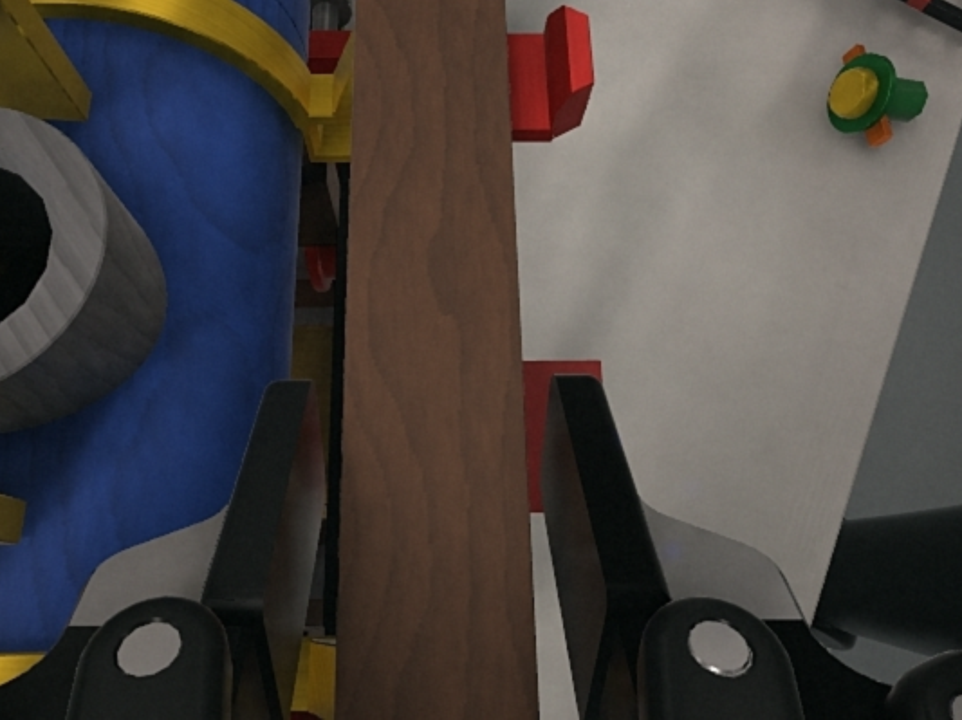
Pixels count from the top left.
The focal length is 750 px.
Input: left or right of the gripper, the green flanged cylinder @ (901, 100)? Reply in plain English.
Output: The side of the gripper that the green flanged cylinder @ (901, 100) is on is the right.
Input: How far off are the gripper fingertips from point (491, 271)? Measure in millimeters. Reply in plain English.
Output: From the fingertips, the distance to point (491, 271) comes to 23mm.
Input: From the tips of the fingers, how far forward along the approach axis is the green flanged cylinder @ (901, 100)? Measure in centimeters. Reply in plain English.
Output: Measured along the approach axis, the fingertips are short of the green flanged cylinder @ (901, 100) by 29.6cm.
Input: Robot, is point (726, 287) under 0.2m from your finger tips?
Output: No
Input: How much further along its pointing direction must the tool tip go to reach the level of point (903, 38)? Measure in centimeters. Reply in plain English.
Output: The approach-axis offset between the TCP and point (903, 38) is 35.3cm.
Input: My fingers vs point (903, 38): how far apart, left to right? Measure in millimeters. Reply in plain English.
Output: The TCP must translate sideways to align with point (903, 38), by 258mm to the right.
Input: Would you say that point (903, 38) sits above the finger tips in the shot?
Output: Yes.
